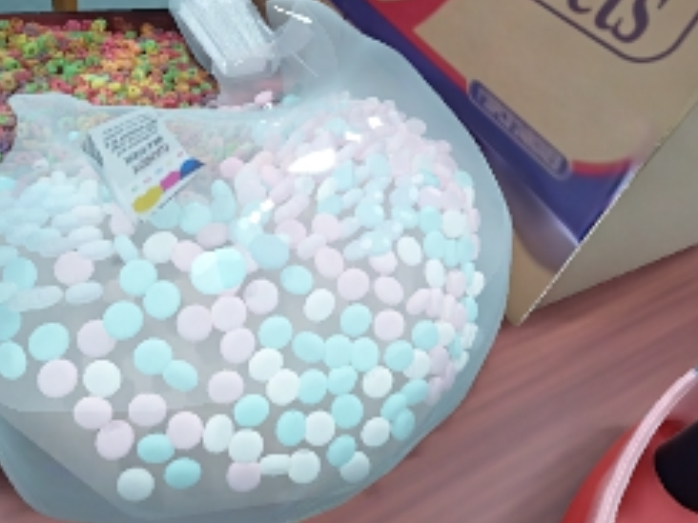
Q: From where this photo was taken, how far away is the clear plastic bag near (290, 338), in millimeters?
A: 376 mm
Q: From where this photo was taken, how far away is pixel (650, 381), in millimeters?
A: 666 mm
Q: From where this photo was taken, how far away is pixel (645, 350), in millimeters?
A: 693 mm
